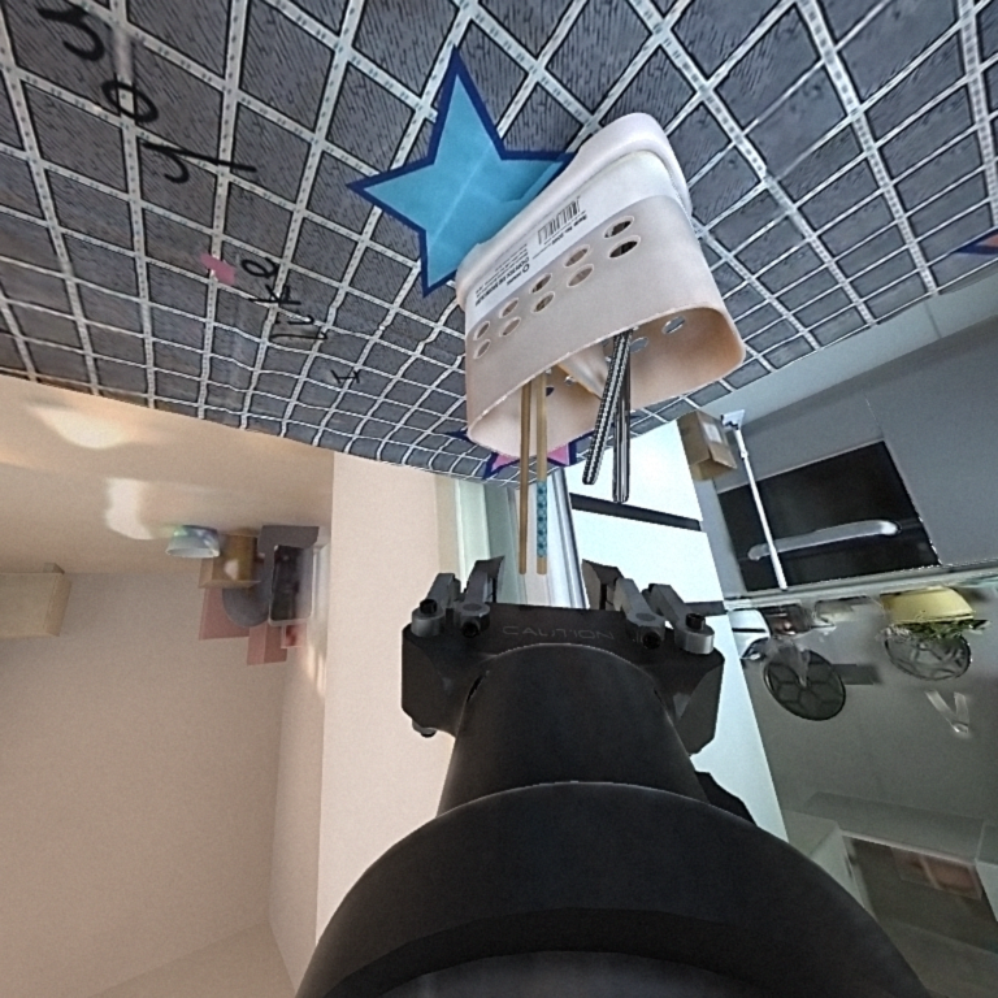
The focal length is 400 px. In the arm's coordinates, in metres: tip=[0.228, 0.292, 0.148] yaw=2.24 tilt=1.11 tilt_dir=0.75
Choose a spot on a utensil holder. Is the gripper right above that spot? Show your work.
Utensil holder: pixel (626, 163)
Going straight down, the gripper lands at: (505, 289)
Gap right in the picture ~ 0.071 m
Gap up in the picture ~ 0.082 m
Picture right, in the arm's axes = (cos(yaw), sin(yaw)) = (cos(2.24), sin(2.24)) = (-0.620, 0.784)
Picture up, in the arm's axes = (-sin(yaw), cos(yaw)) = (-0.784, -0.620)
Move = gap right * picture right + gap up * picture up = 0.071 * (-0.620, 0.784) + 0.082 * (-0.784, -0.620) = (-0.108, 0.005) m
Target = tip + move = (0.228, 0.292) + (-0.108, 0.005) = (0.120, 0.297) m
Distance to move = sqrt((-0.108)**2 + 0.005**2) = 0.108 m
Lined up (within 0.02 m)? 0.108 >= 0.02, so no
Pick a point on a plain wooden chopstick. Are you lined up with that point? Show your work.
Plain wooden chopstick: pixel (521, 546)
Going straight down, the gripper lands at: (505, 289)
Gap right in the picture ~ -0.009 m, ignoring height (the point only appears right of the landing spot because of the viewpoint)
Gap up in the picture ~ -0.091 m
Picture right, in the arm's axes = (cos(yaw), sin(yaw)) = (cos(2.24), sin(2.24)) = (-0.620, 0.784)
Picture up, in the arm's axes = (-sin(yaw), cos(yaw)) = (-0.784, -0.620)
Move = gap right * picture right + gap up * picture up = -0.009 * (-0.620, 0.784) + (-0.091) * (-0.784, -0.620) = (0.077, 0.049) m
Target = tip + move = (0.228, 0.292) + (0.077, 0.049) = (0.305, 0.341) m
Distance to move = sqrt(0.077**2 + 0.049**2) = 0.091 m
Lined up (within 0.02 m)? 0.091 >= 0.02, so no
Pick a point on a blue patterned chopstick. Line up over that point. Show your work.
Blue patterned chopstick: pixel (541, 533)
Going straight down, the gripper lands at: (505, 289)
Gap right in the picture ~ 0.008 m
Gap up in the picture ~ -0.084 m
Picture right, in the arm's axes = (cos(yaw), sin(yaw)) = (cos(2.24), sin(2.24)) = (-0.620, 0.784)
Picture up, in the arm's axes = (-sin(yaw), cos(yaw)) = (-0.784, -0.620)
Move = gap right * picture right + gap up * picture up = 0.008 * (-0.620, 0.784) + (-0.084) * (-0.784, -0.620) = (0.061, 0.058) m
Target = tip + move = (0.228, 0.292) + (0.061, 0.058) = (0.289, 0.350) m
Distance to move = sqrt(0.061**2 + 0.058**2) = 0.084 m
Lined up already (within 0.02 m)? 0.084 >= 0.02, so no
